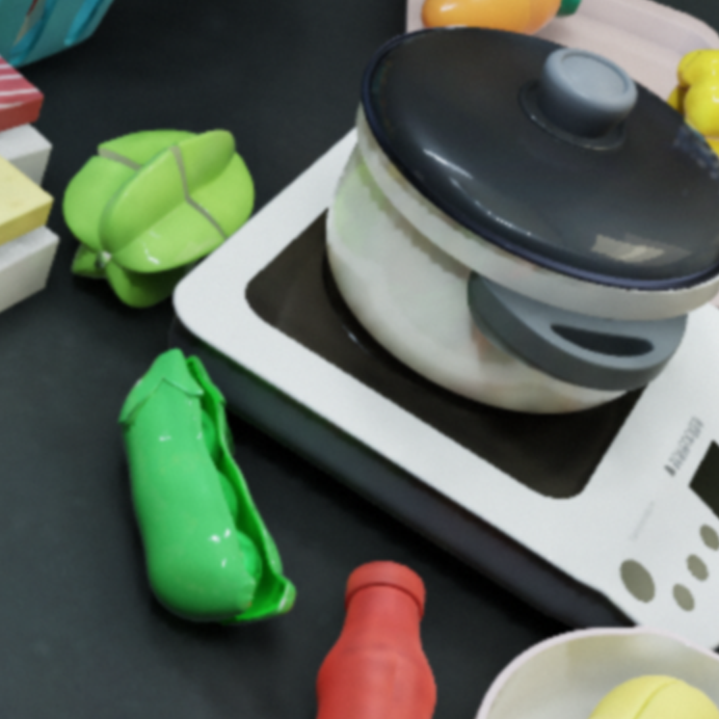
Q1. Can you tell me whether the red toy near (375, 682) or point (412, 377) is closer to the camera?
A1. the red toy near (375, 682)

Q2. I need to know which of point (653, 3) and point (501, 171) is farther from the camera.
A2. point (653, 3)

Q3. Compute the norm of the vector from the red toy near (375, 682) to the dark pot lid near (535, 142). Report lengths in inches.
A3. 6.0 in

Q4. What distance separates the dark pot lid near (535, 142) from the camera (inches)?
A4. 18.3 in

